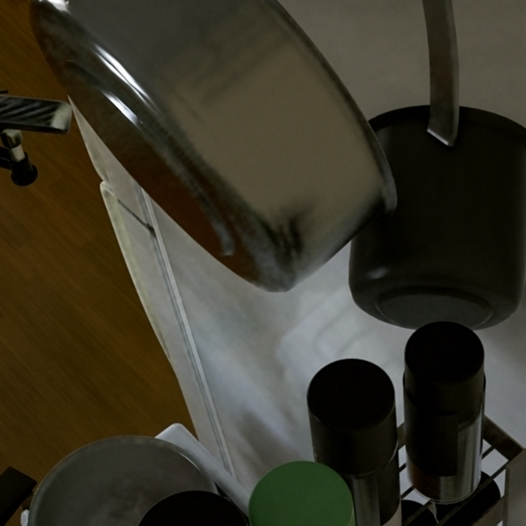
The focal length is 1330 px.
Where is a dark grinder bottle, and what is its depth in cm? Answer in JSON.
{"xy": [437, 449], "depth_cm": 74.6}
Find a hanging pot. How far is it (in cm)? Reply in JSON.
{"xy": [137, 69], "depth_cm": 68.2}
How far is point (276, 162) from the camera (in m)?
0.695
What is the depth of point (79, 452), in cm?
153.5
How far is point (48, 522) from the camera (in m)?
1.531
